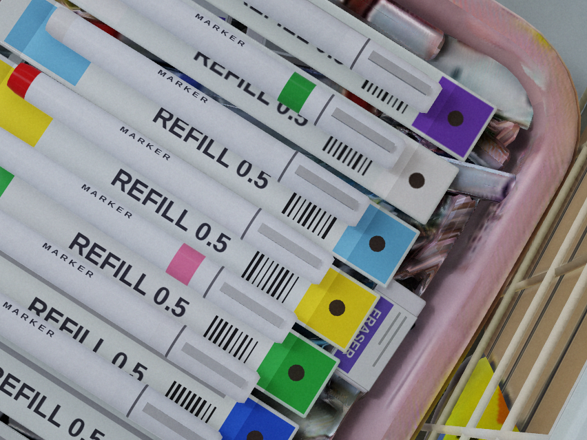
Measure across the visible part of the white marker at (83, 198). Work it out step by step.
Real size: about 1.3 cm
Edge pixels: (74, 214), (93, 184)
Size in pixels = sqrt((93 - 74)^2 + (214 - 184)^2) = 36 px
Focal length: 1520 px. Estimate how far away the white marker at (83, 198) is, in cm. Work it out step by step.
Depth = focal length * real size / size in pixels = 1520 * 1.3 / 36 = 54.9 cm
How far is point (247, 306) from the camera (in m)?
0.559
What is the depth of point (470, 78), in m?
0.599
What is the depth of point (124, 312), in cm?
55.9
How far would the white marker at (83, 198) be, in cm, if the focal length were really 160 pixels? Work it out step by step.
Depth = focal length * real size / size in pixels = 160 * 1.3 / 36 = 5.8 cm
